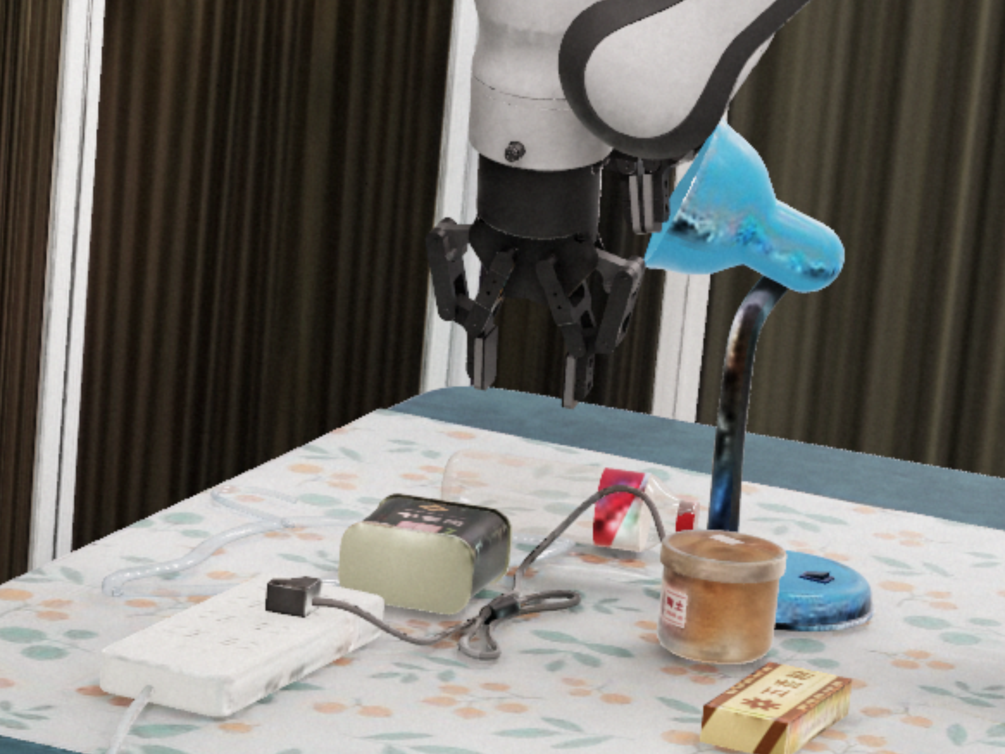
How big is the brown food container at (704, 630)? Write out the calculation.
True span ≈ 7.6 cm
Opposite edges: (658, 611), (773, 623)
Span in pixels = √((773 - 658)² + (623 - 611)²) = 116 px
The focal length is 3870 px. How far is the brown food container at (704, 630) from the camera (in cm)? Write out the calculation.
Distance from the camera = focal length · true span / span in pixels = 3870 · 7.6 / 116 = 253.6 cm
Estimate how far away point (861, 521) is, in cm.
294.7
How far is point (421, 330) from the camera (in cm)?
336.3
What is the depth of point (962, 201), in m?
3.955
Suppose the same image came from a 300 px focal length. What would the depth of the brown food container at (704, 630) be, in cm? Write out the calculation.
Distance from the camera = focal length · true span / span in pixels = 300 · 7.6 / 116 = 19.7 cm
